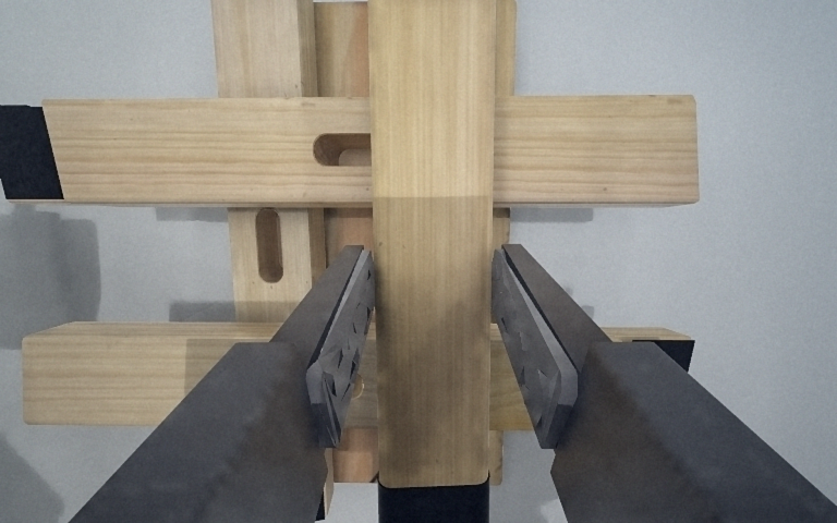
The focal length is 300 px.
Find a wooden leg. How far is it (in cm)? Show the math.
Location: (329, 154)
Edge pixels: (186, 98), (186, 206)
Span in the image = 206 - 98 = 108 px
Actual span ≈ 3.5 cm
Depth = focal length · actual span / span in the image = 300 · 3.5 / 108 = 9.7 cm
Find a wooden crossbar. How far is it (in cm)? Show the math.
Location: (436, 287)
Edge pixels: (374, 261), (491, 261)
Span in the image = 491 - 374 = 117 px
Actual span ≈ 2.7 cm
Depth = focal length · actual span / span in the image = 300 · 2.7 / 117 = 6.9 cm
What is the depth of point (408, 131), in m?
0.066
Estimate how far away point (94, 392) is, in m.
0.107
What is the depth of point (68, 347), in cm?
10.5
